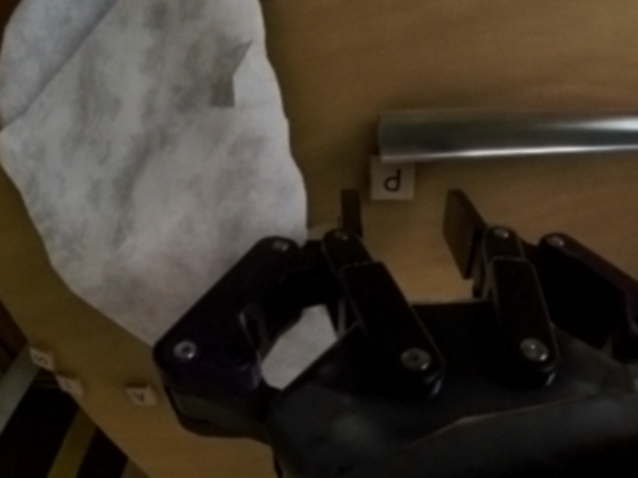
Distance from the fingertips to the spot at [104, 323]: 196 millimeters.
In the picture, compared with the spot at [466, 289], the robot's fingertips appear higher.
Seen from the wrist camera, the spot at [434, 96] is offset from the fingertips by 15 millimeters to the right.
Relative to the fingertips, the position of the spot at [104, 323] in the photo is lower.
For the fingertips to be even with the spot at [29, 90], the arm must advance 5 millimeters.
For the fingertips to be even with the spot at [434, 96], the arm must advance 16 millimeters.
